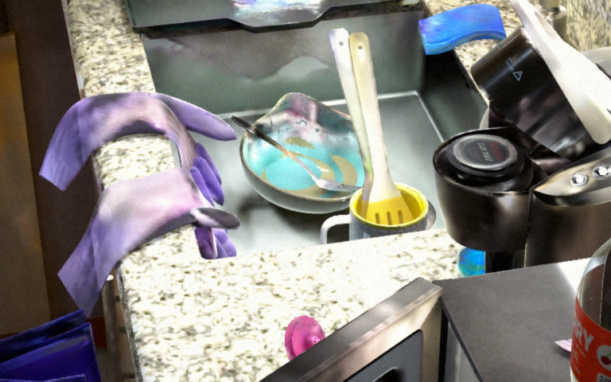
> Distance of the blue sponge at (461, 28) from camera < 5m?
Yep
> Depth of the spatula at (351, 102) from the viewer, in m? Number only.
1.85
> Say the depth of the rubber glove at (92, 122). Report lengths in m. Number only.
1.83
